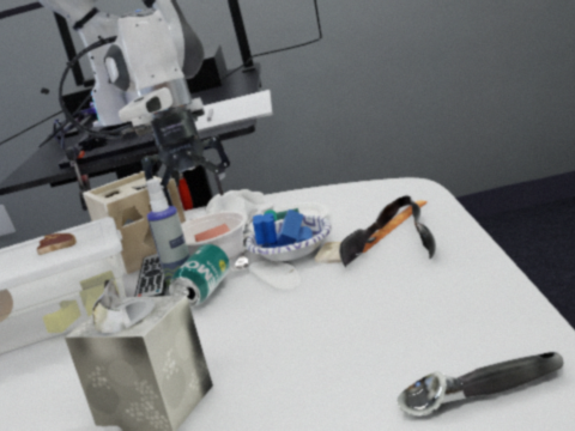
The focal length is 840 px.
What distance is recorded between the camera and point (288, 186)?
3401mm

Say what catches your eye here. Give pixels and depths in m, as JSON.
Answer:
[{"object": "green can", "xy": [210, 271], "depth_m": 1.341}, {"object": "clear storage box", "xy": [73, 304], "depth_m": 1.331}, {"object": "spray bottle", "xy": [175, 238], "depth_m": 1.379}, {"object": "black handled utensil", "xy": [424, 389], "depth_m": 0.933}, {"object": "cube tissue box", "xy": [144, 392], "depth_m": 0.981}]

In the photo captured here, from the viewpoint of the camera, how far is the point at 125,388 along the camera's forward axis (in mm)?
991

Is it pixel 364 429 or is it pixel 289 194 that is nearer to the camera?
pixel 364 429

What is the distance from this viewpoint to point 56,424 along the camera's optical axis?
1076 millimetres

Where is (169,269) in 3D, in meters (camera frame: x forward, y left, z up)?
(1.394, 0.196, -0.091)

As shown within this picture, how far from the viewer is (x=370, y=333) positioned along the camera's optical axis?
111.7cm

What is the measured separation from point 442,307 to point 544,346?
178 millimetres

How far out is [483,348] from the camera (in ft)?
3.33

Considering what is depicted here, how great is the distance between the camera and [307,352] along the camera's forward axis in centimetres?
110.7

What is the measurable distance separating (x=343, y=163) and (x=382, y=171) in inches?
6.43

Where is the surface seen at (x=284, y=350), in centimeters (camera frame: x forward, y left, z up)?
(112.7, 0.4, -18.0)

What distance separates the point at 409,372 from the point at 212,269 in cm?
44.6

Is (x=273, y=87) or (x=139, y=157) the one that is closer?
(x=139, y=157)

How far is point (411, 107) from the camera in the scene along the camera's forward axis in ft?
10.87

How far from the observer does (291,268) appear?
4.548 feet

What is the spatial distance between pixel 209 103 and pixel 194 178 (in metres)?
0.56

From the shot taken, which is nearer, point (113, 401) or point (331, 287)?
point (113, 401)
